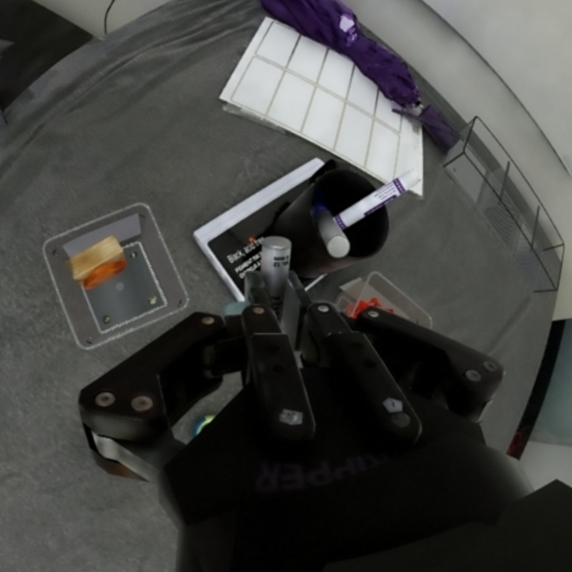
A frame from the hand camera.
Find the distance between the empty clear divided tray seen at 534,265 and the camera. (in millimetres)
554
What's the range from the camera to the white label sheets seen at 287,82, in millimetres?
450
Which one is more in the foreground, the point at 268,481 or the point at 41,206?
point at 268,481
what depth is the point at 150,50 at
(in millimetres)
380
